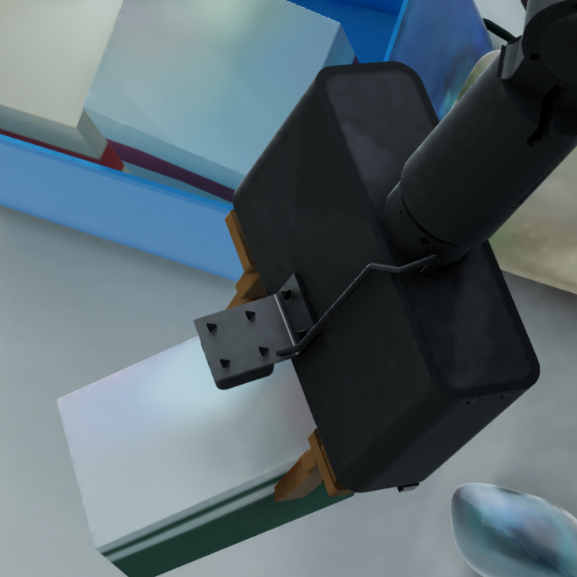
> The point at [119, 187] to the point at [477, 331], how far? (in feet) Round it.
Roughly 1ft.
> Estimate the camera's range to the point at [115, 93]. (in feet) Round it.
Roughly 4ft.
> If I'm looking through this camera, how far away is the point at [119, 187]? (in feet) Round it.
Roughly 4ft.
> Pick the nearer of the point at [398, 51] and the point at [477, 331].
The point at [477, 331].
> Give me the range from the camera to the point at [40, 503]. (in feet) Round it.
Roughly 4ft.
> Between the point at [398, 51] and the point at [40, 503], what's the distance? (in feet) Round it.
Roughly 1ft.
